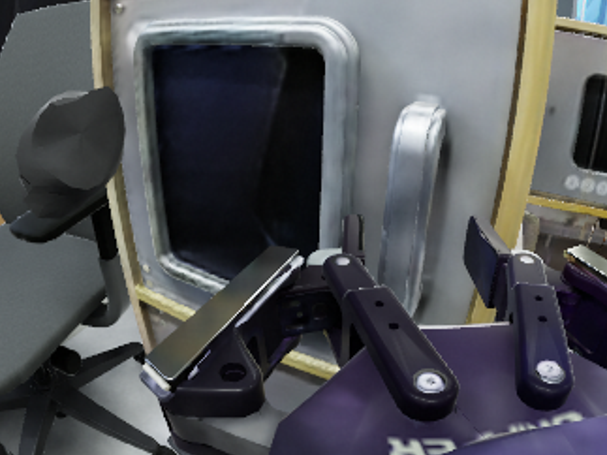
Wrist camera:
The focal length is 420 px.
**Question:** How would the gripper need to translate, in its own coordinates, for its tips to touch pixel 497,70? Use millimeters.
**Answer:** About 34 mm to the right, 68 mm up and 12 mm forward.

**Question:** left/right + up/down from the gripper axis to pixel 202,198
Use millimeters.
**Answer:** In the end effector's frame, pointing the fingers straight at pixel 202,198 calls for a shift of 118 mm to the left and 15 mm down.

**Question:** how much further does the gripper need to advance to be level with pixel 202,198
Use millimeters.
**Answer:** Estimated 74 mm.

